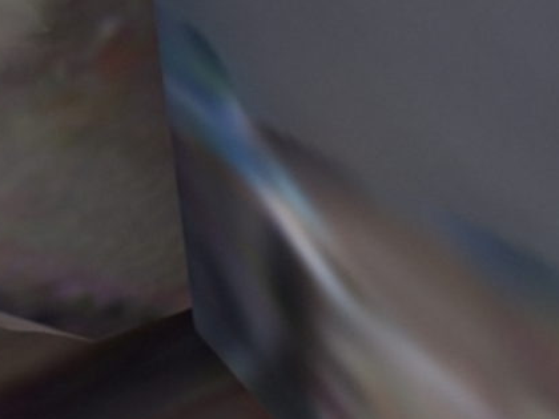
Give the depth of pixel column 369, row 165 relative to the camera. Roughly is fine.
Around 20 centimetres
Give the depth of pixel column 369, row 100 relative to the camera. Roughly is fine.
Around 19 centimetres
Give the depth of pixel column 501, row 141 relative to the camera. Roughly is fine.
Around 17 centimetres
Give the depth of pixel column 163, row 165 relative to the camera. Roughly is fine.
Around 30 centimetres
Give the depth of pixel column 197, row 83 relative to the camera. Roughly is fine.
Around 25 centimetres
